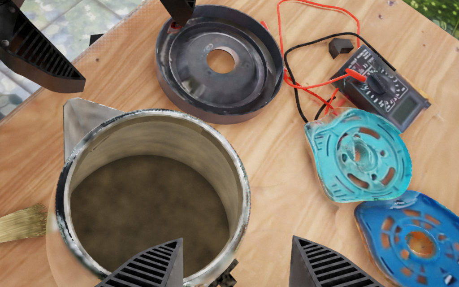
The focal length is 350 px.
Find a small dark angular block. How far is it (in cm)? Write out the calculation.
Position in the image: (343, 45)
Opposite edges: (328, 50), (350, 41)
Apparent size = √((350 − 328)² + (50 − 41)²) = 24 px
Real size ≈ 3.4 cm
Depth = focal length × real size ÷ apparent size = 350 × 3.4 ÷ 24 = 49.6 cm
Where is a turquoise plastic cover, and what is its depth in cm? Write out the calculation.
Position in the image: (368, 171)
Opposite edges: (345, 106), (374, 200)
Apparent size = √((374 − 345)² + (200 − 106)²) = 98 px
Real size ≈ 11.7 cm
Depth = focal length × real size ÷ apparent size = 350 × 11.7 ÷ 98 = 41.8 cm
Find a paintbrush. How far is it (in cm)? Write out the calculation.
Position in the image: (28, 226)
Opposite edges: (21, 209), (25, 238)
Apparent size = √((25 − 21)² + (238 − 209)²) = 29 px
Real size ≈ 2.5 cm
Depth = focal length × real size ÷ apparent size = 350 × 2.5 ÷ 29 = 30.2 cm
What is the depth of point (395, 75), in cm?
48.2
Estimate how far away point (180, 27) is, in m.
0.43
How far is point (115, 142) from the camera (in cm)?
28.1
